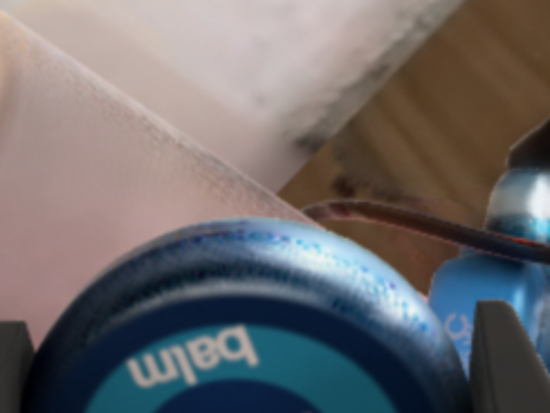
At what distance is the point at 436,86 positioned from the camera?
41.5 cm

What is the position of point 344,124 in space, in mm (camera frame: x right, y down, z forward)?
(24, -28, 436)

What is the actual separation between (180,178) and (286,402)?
155 mm

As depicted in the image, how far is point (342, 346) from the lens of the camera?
0.12m

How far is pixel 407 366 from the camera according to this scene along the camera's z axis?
11.9 centimetres

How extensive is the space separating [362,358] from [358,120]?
31.7cm

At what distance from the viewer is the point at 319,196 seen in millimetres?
428

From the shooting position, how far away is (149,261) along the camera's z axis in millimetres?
119

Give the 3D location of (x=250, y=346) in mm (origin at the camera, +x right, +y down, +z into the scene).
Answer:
(-2, 13, 120)

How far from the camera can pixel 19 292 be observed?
0.25m

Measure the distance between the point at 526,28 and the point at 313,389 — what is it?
0.980 ft

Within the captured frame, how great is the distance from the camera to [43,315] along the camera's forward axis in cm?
25.2

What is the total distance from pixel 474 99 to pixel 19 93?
0.635ft

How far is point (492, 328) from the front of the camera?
0.378 feet

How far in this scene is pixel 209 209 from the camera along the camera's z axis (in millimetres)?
277

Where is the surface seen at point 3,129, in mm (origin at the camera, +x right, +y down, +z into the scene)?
(-49, -14, 238)

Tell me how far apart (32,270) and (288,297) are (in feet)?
0.45
